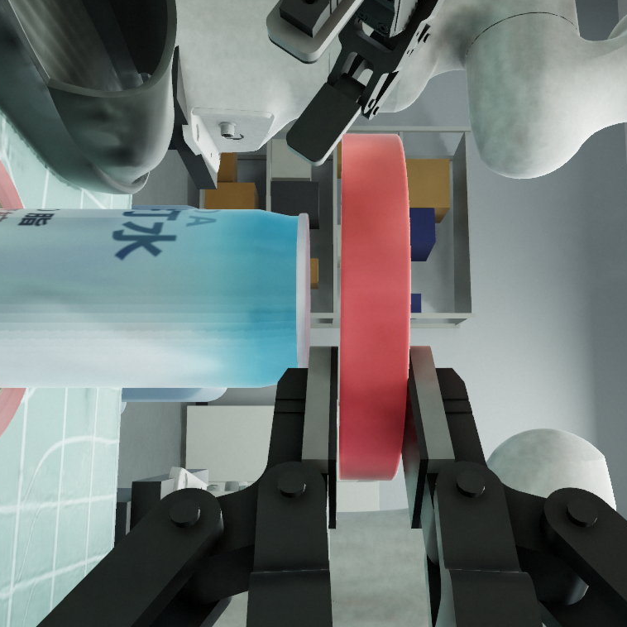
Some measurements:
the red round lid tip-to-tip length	85 mm
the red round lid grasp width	15 mm
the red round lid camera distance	134 mm
